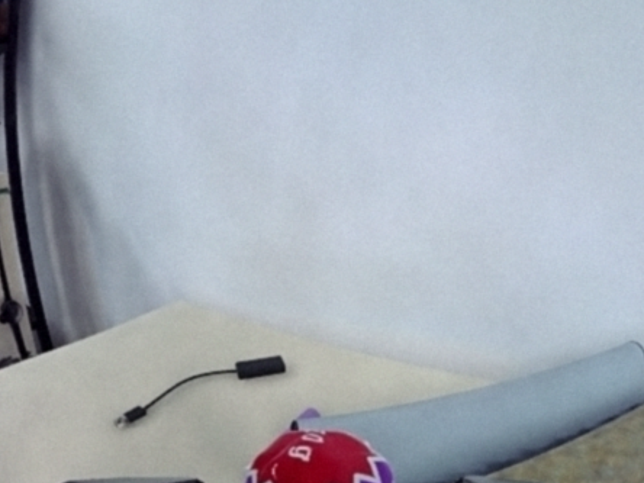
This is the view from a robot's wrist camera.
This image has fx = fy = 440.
Query: The surface at (x=6, y=45): how much farther than the surface at (x=42, y=418)?
(1) 23 inches (2) 45 inches
Result: 1
Query: How far is the surface at (x=221, y=380) located from the surface at (x=184, y=373)?
(1) 2 inches (2) 5 inches (3) 3 inches (4) 8 inches
Result: 1
Query: Work out how far the surface at (x=405, y=376) is from the camera's viewpoint.
(1) 7 inches (2) 22 inches (3) 13 inches
Result: 2
Query: Determine the additional camera distance of the surface at (x=221, y=380) over the surface at (x=256, y=464).
(1) 66 inches (2) 19 inches (3) 10 inches (4) 36 inches
Result: 2
Query: What is the distance between the camera and the surface at (x=184, y=373)?
(1) 8 inches (2) 37 inches (3) 23 inches (4) 14 inches
Result: 3
Query: In this image, is the surface at (x=113, y=361) over 11 inches away from the camera?
(1) Yes (2) No
Result: 1
Query: Report the point-to-point distance between the surface at (x=6, y=45) and the surface at (x=256, y=464).
(1) 124 inches (2) 60 inches (3) 14 inches (4) 29 inches
Result: 2
Query: So how far is the surface at (x=42, y=418) from the surface at (x=113, y=361)?
(1) 6 inches (2) 3 inches (3) 25 inches (4) 13 inches
Result: 1
